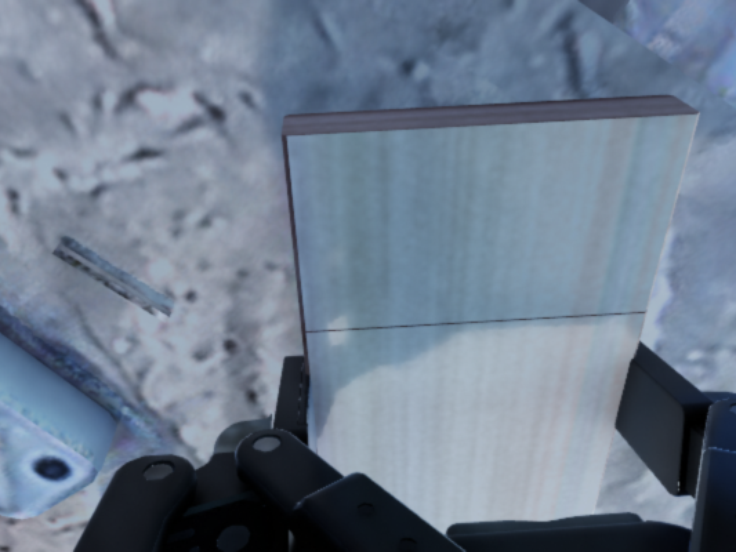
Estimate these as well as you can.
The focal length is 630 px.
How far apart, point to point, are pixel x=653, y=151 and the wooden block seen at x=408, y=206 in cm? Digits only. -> 4.7
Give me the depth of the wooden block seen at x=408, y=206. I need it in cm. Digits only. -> 12.2
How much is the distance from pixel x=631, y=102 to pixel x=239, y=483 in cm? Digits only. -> 10.2
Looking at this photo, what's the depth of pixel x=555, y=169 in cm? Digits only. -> 12.0
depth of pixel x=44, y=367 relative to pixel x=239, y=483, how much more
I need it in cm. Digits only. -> 11.8
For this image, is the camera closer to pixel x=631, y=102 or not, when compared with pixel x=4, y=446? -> yes
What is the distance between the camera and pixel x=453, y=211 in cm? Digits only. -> 12.3
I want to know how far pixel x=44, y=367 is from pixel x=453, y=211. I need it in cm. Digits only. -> 17.9
